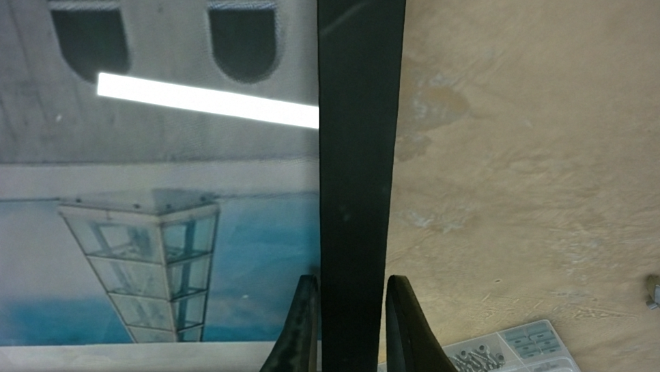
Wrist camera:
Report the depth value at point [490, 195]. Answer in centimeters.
24.1 centimeters.
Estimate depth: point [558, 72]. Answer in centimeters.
18.6 centimeters.
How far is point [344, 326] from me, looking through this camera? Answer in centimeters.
13.9 centimeters.
